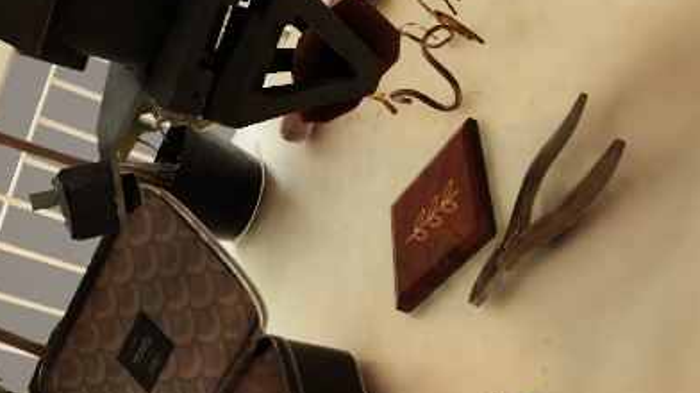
Depth of the reddish-brown square case seen at <431, 227> from the viewer? A rough figure will do.
47 cm
In three-dimensional space, how far apart are the spot at <113, 109> and the reddish-brown square case seen at <431, 227>? A rough figure will do.
16 cm
What's the camera's distance to the spot at <209, 199>? A rough figure will do.
72 cm
